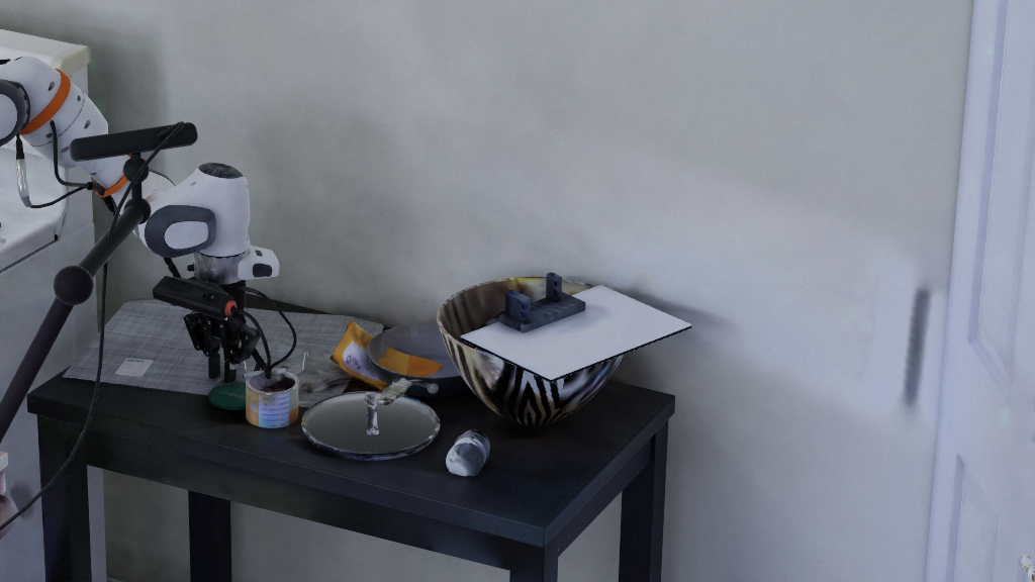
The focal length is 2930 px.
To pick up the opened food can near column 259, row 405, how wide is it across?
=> Around 0.08 m
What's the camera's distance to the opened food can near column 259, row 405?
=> Around 4.48 m
